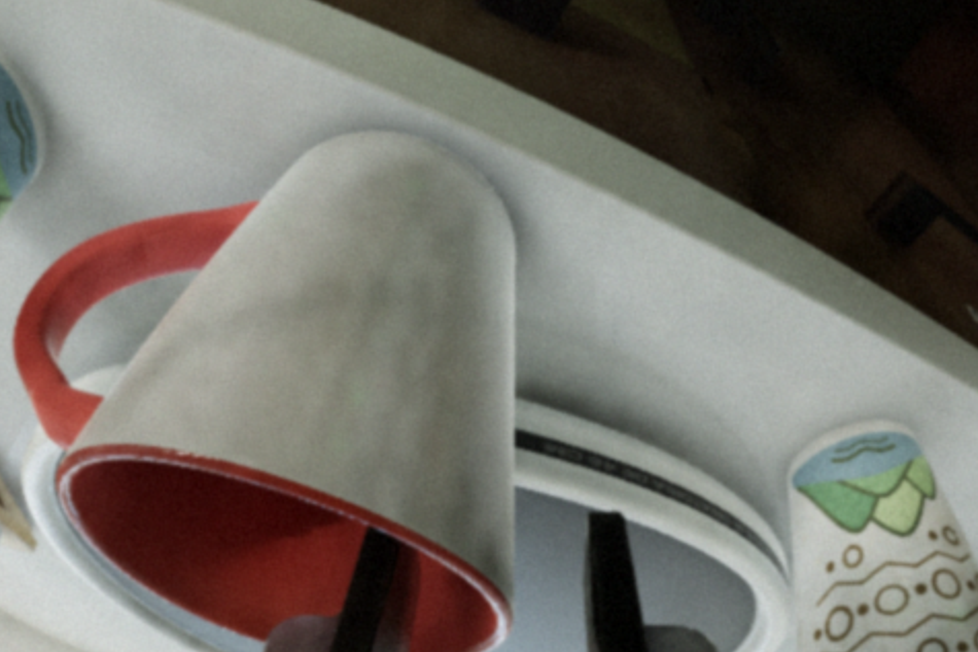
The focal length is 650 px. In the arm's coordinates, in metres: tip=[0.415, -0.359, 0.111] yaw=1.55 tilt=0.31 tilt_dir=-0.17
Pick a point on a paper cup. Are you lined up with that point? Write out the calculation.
Paper cup: at (857, 570)
Where the gripper would land: (512, 403)
Error right in the picture ≈ 0.113 m
Error up in the picture ≈ -0.077 m
Picture right, in the arm's axes = (cos(yaw), sin(yaw)) = (cos(1.55), sin(1.55)) = (0.021, 1.000)
Picture up, in the arm's axes = (-sin(yaw), cos(yaw)) = (-1.000, 0.021)
Move = error right × picture right + error up × picture up = 0.113 × (0.021, 1.000) + (-0.077) × (-1.000, 0.021) = (0.079, 0.111) m
Target = tip + move = (0.415, -0.359) + (0.079, 0.111) = (0.494, -0.248) m
Length of the move = √(0.079² + 0.111²) = 0.136 m
Lined up (within 0.02 m)? 0.136 ≥ 0.02, so no
